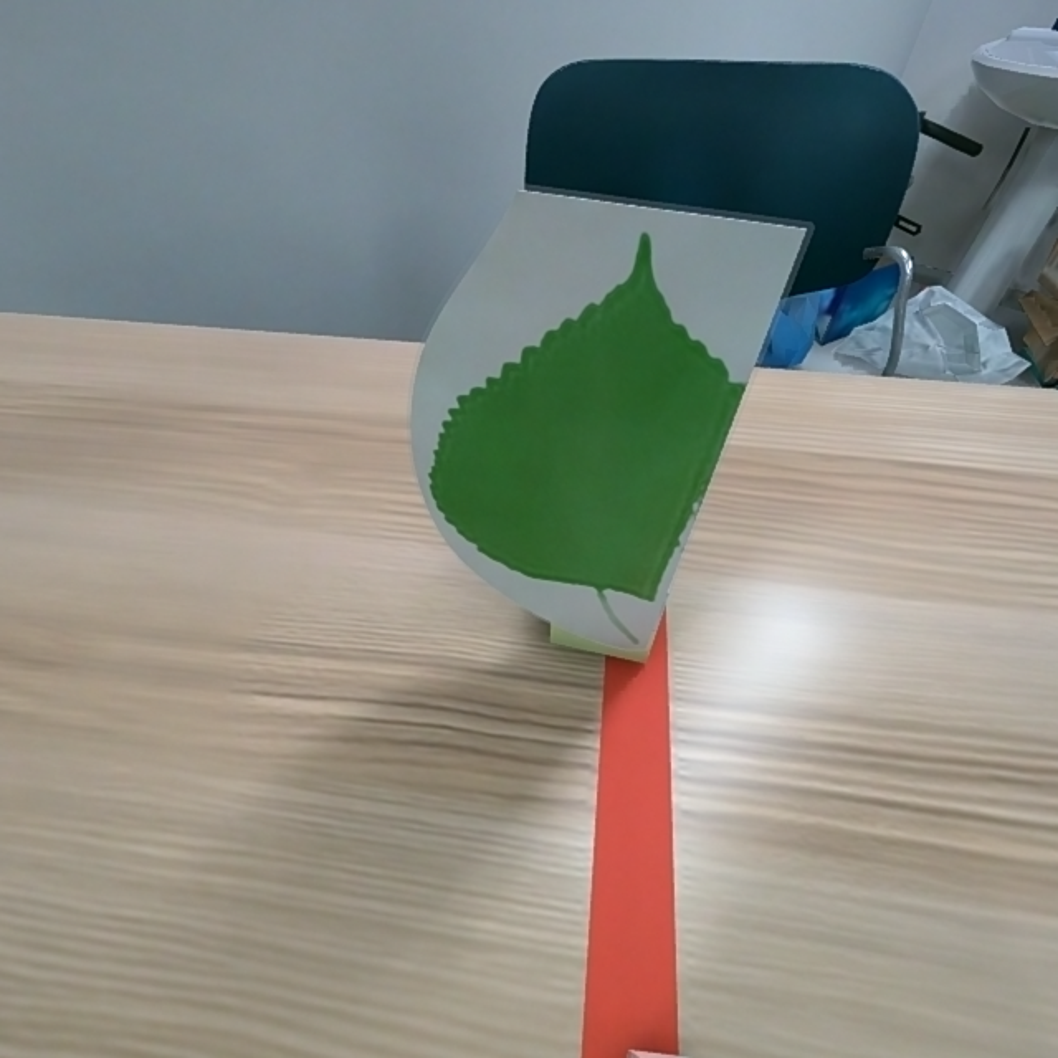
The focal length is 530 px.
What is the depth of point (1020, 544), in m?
0.207
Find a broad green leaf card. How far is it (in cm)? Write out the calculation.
Location: (582, 392)
Edges: (424, 332), (727, 450)
Span in pixels = sqrt((727 - 424)^2 + (450 - 332)^2) = 325 px
True span ≈ 6.0 cm
Depth = focal length * true span / span in pixels = 530 * 6.0 / 325 = 9.8 cm
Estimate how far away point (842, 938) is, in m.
0.124
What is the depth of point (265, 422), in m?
0.259
